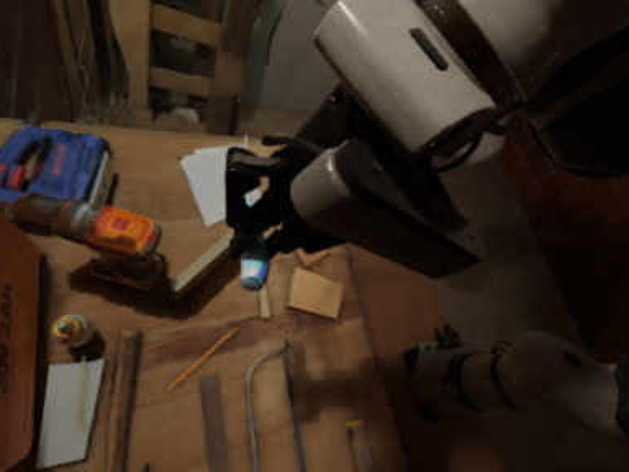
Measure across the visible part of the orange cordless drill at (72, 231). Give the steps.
Actual span: about 23.8 cm
Edges: (13, 215), (165, 258)
Span in pixels = sqrt((165 - 13)^2 + (258 - 215)^2) = 158 px
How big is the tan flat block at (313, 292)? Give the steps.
Actual span: about 13.2 cm
Edges: (290, 286), (341, 301)
Span in pixels = sqrt((341 - 290)^2 + (301 - 286)^2) = 53 px
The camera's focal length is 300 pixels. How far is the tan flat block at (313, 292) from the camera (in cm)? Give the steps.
Distance from the camera = focal length * actual span / span in pixels = 300 * 13.2 / 53 = 74.7 cm
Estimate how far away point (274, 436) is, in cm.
58.7
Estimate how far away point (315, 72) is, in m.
1.772
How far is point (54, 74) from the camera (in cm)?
105.7
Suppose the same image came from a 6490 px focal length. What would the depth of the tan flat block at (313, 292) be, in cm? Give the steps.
Distance from the camera = focal length * actual span / span in pixels = 6490 * 13.2 / 53 = 1616.4 cm
